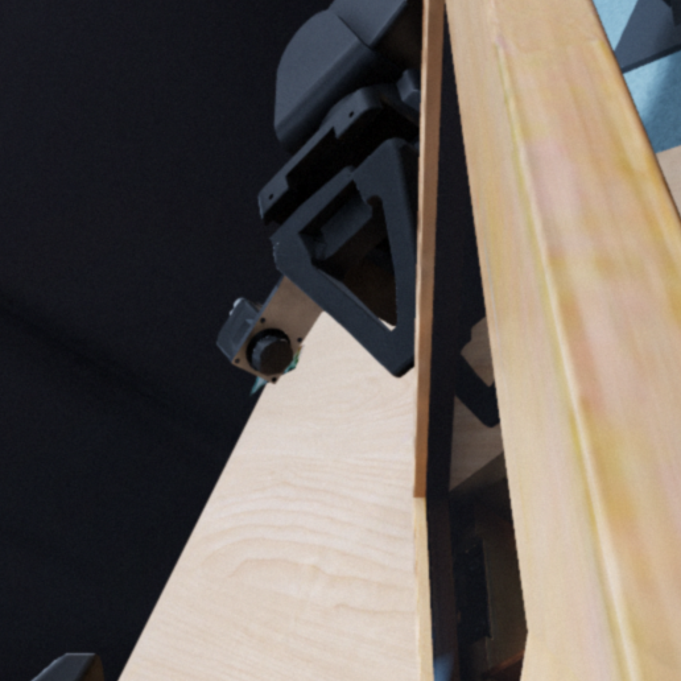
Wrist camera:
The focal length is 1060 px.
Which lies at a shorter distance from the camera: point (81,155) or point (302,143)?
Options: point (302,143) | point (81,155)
point (302,143)
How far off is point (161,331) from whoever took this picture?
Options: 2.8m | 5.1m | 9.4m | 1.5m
1.5m
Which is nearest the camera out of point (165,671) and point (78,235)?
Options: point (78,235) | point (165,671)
point (165,671)
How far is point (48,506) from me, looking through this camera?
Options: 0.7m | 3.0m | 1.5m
1.5m
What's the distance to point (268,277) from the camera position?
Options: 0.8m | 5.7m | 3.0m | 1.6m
1.6m
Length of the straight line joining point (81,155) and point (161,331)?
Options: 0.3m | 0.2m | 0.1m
0.3m
